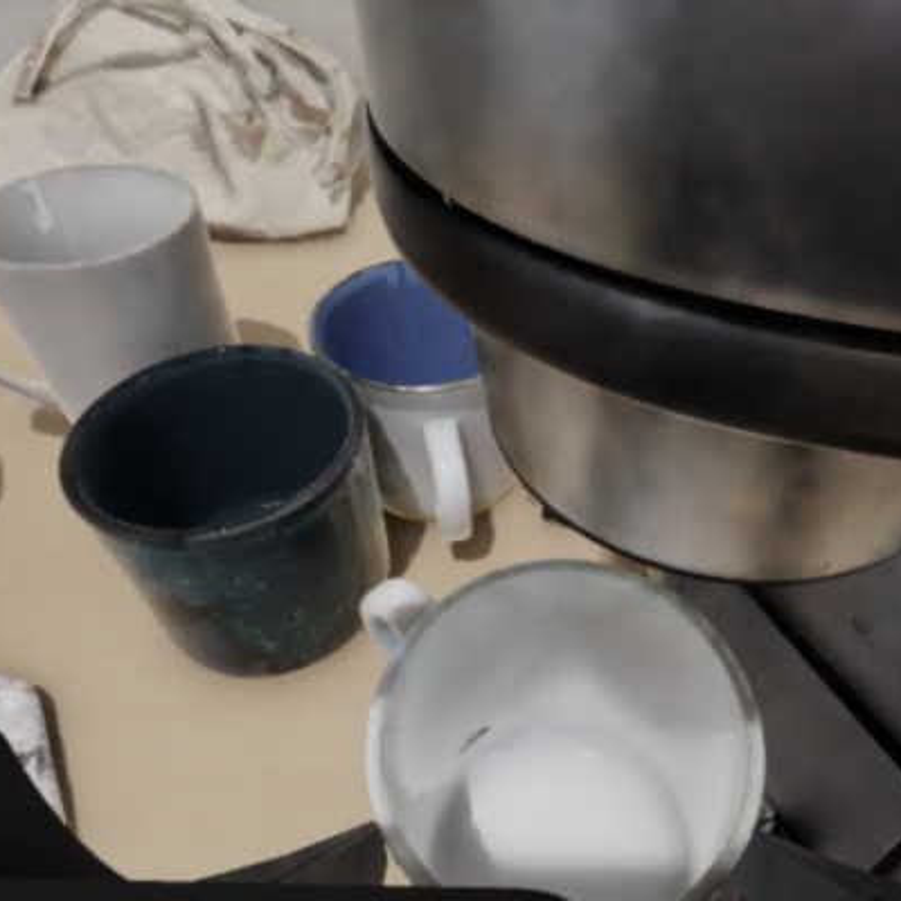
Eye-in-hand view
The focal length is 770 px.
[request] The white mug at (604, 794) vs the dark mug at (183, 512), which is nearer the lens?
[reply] the white mug
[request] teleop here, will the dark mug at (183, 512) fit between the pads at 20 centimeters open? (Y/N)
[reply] Y
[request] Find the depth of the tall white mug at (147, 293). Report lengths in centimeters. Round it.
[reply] Close to 31 centimeters.
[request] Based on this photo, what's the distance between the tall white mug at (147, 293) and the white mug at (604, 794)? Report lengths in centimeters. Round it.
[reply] They're about 26 centimeters apart.
